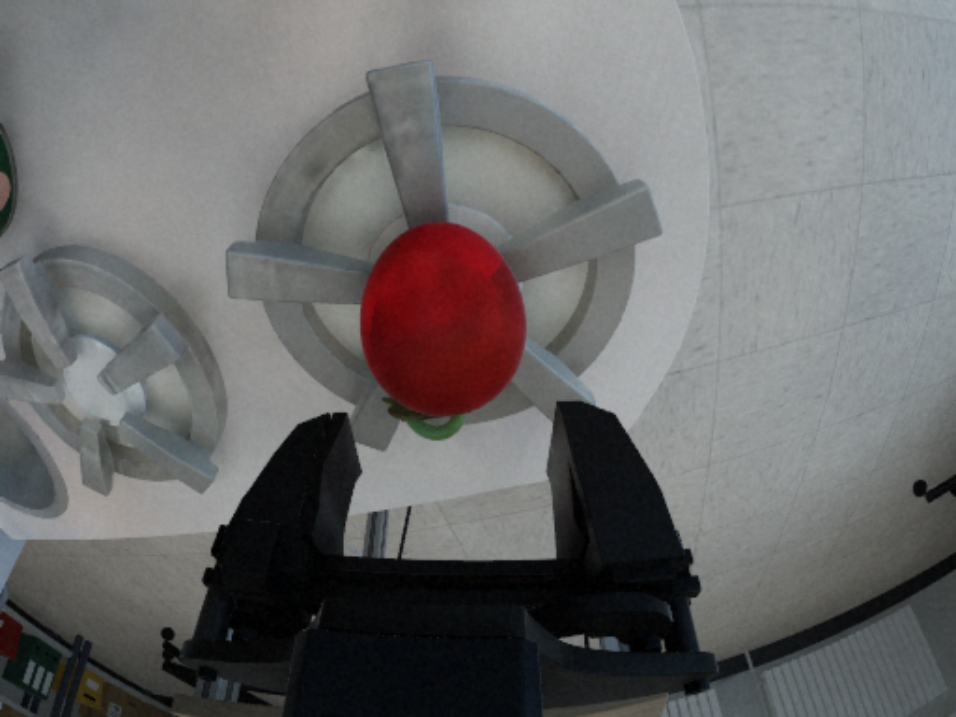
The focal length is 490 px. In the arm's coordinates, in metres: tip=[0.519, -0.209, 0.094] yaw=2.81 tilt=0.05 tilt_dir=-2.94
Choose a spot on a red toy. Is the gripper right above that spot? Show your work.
Red toy: pixel (445, 329)
Spot straight below the gripper: (450, 412)
Gap right in the image ≈ -0.001 m
Gap up in the image ≈ 0.028 m
Image right, in the arm's axes = (cos(yaw), sin(yaw)) = (cos(2.81), sin(2.81)) = (-0.946, 0.326)
Image up, in the arm's axes = (-sin(yaw), cos(yaw)) = (-0.326, -0.946)
Move = gap right × image right + gap up × image up = -0.001 × (-0.946, 0.326) + 0.028 × (-0.326, -0.946) = (-0.008, -0.027) m
Target = tip + move = (0.519, -0.209) + (-0.008, -0.027) = (0.511, -0.236) m
Distance to move = √((-0.008)² + (-0.027)²) = 0.028 m
Lined up (within 0.02 m)? 0.028 ≥ 0.02, so no
